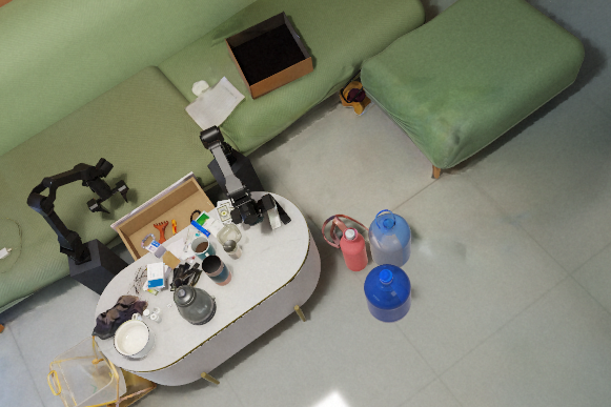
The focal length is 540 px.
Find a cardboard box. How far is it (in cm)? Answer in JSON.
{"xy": [264, 61], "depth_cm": 276.8}
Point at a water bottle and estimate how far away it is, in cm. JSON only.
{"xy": [384, 228], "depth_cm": 242.8}
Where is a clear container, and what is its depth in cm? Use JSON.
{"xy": [77, 360], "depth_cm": 239.8}
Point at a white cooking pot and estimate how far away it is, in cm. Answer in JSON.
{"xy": [125, 342], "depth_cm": 216.8}
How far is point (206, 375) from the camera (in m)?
2.382
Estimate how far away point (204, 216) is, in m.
2.377
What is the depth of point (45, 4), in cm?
248.5
